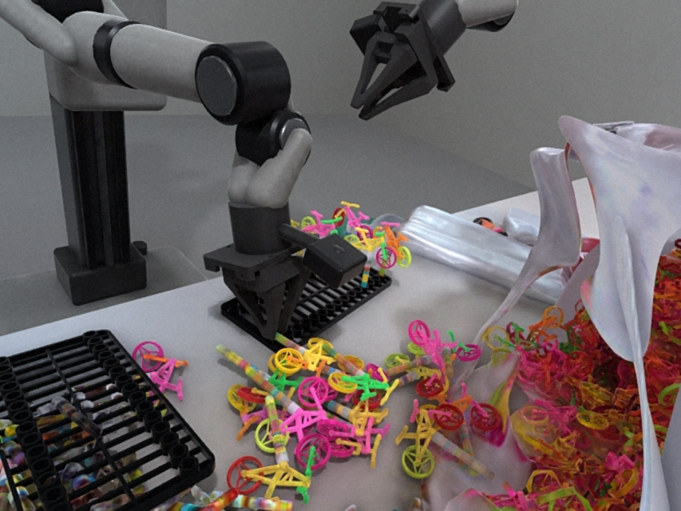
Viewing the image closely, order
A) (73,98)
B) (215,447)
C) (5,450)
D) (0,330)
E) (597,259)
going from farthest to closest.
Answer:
1. (0,330)
2. (73,98)
3. (597,259)
4. (215,447)
5. (5,450)

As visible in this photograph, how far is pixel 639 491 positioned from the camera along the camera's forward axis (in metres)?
0.35

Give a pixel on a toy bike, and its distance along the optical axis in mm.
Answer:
[603, 394], 420 mm

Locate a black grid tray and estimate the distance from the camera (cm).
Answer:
[2, 366], 39.5 cm

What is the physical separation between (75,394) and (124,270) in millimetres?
737

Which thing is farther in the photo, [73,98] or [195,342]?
[73,98]

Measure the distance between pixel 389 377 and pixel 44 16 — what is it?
0.51 meters

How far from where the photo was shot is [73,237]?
998 millimetres

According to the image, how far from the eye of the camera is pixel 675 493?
0.629 ft

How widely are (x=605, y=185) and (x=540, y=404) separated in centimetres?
31.0

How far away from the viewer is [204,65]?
37.1 cm

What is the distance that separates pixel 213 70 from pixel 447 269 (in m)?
0.47

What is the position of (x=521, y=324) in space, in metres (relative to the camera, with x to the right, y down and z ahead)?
(0.252, 0.096, 0.615)

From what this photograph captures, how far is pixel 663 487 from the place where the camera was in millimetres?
192

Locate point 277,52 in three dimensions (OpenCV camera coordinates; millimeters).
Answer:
(-54, -174, 390)

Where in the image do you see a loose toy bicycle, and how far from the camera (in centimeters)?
(237, 404), 39.5 centimeters

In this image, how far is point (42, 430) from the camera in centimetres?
33.8

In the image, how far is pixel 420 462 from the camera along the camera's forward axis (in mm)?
389

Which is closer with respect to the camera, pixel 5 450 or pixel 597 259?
pixel 5 450

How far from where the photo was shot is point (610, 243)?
236mm
